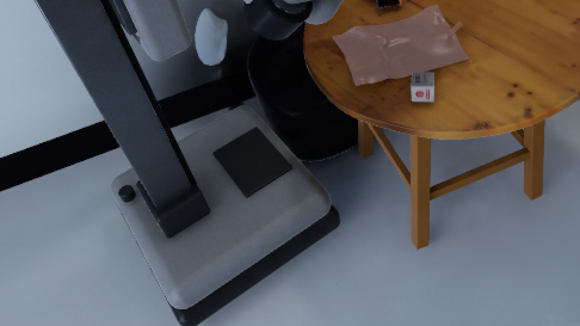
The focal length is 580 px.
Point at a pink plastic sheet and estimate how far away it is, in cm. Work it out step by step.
Position in the image: (429, 28)
Edges: (346, 60), (453, 32)
Apparent size = √((453 − 346)² + (60 − 32)²) = 111 px
True size ≈ 24.5 cm
Depth = focal length × true size / apparent size = 580 × 24.5 / 111 = 128.0 cm
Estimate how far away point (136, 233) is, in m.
1.50
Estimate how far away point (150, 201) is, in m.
1.45
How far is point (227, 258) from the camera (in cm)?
139.8
